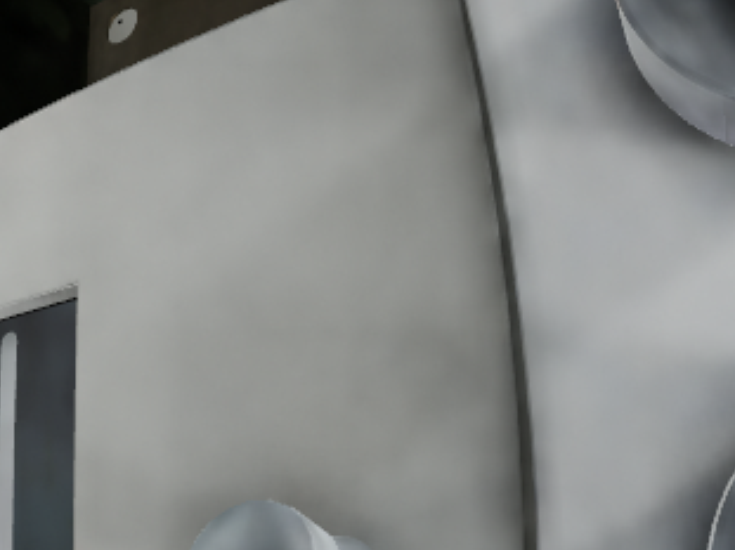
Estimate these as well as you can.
How far is pixel (280, 114) away from pixel (320, 522)?
A. 0.07 meters B. 0.03 meters
A.
How far is pixel (112, 359) away from pixel (584, 135)?
A. 0.09 meters B. 0.05 meters C. 0.03 meters D. 0.01 meters
A.
How far is pixel (263, 449) away from pixel (43, 218)?
A. 0.11 meters B. 0.07 meters
B.
Depth estimate for pixel (112, 359), please.
A. 0.14 meters B. 0.09 meters
A.
Looking at this photo, what's the depth of pixel (263, 449)?
A. 0.23 meters B. 0.06 meters C. 0.03 meters D. 0.12 meters
D.
Pixel (43, 218) vs pixel (584, 135): is the first one nearer the camera?
A. Yes B. No
B.
How far away from the viewer does pixel (280, 114) sit?
A. 0.14 meters B. 0.20 meters
A.
i need the depth for pixel (320, 522)
A. 0.36 meters B. 0.20 meters C. 0.11 meters D. 0.06 meters
C.
